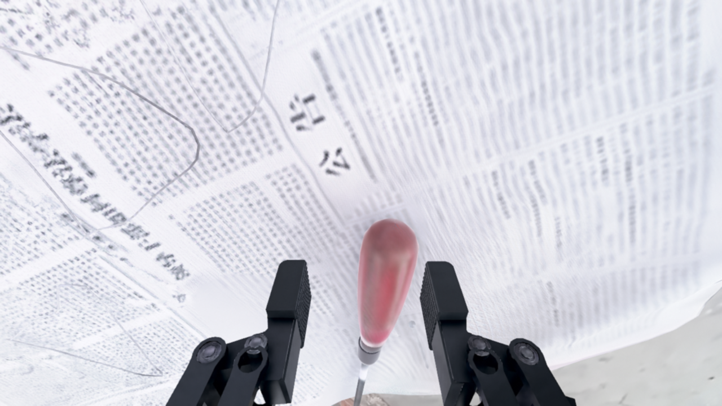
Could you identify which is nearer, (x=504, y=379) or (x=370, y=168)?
(x=504, y=379)

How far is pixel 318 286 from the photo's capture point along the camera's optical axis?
15.9 cm

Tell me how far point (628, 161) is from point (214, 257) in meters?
0.183

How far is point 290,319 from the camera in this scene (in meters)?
0.079

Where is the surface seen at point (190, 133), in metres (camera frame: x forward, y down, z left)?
(0.112, -0.026, 0.064)

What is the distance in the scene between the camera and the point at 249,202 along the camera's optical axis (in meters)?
0.131

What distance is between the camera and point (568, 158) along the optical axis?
116 millimetres

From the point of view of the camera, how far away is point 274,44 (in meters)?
0.098

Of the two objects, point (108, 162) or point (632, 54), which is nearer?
point (632, 54)

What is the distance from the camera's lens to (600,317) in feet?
0.480

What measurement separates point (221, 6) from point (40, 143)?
93mm

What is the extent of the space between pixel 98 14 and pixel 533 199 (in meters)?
0.168

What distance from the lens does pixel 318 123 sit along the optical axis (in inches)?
4.34

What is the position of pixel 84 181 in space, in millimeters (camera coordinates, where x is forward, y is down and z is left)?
(124, -9, 114)

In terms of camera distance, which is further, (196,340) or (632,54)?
(196,340)

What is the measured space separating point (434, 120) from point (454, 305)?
6.7 cm

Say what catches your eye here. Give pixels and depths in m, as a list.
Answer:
- red handled screwdriver [381,294]: 0.124 m

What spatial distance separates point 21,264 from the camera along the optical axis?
0.150m
